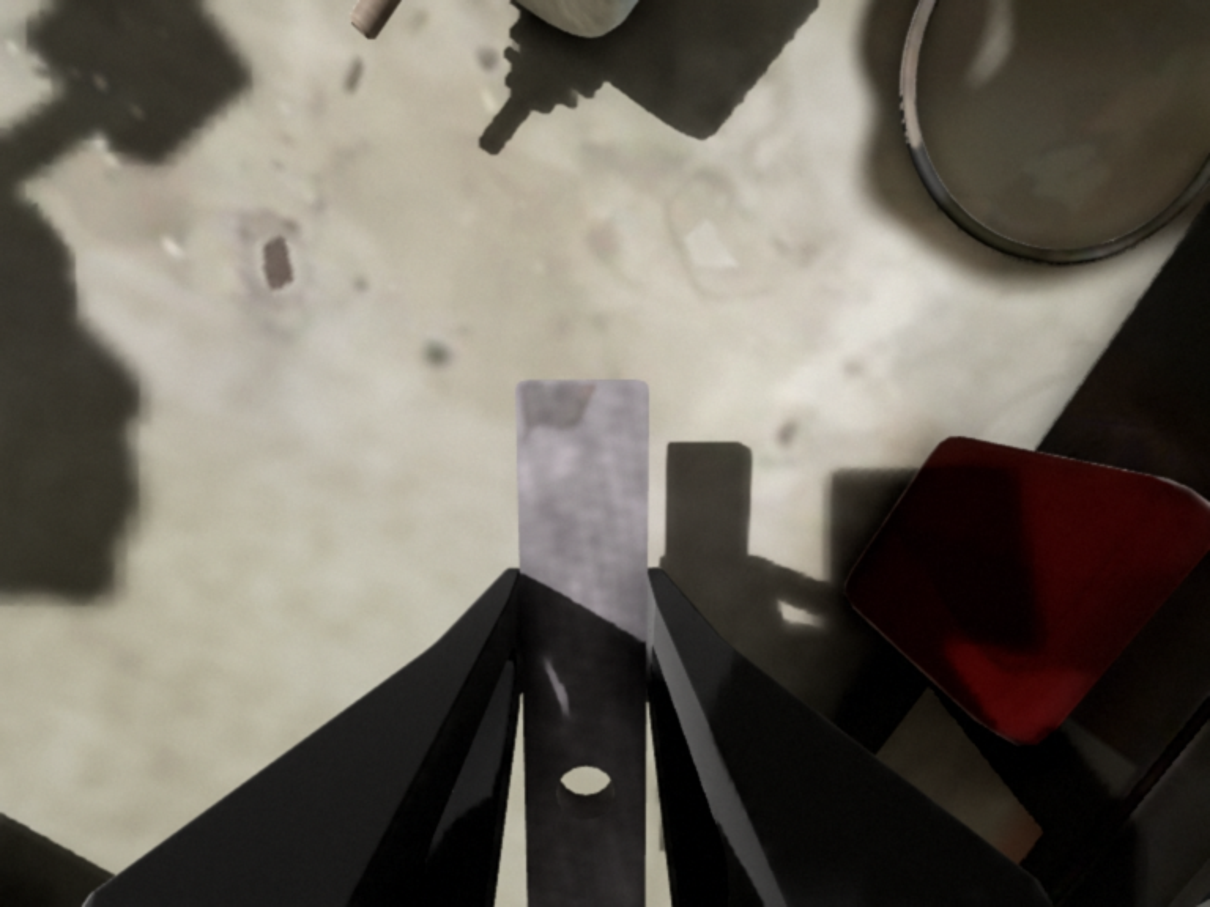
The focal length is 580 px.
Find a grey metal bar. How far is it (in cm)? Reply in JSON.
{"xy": [586, 641], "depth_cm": 11.1}
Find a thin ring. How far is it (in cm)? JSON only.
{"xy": [916, 140], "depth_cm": 17.5}
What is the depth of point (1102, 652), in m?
0.116
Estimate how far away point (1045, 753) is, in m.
0.126
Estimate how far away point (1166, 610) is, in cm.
12.1
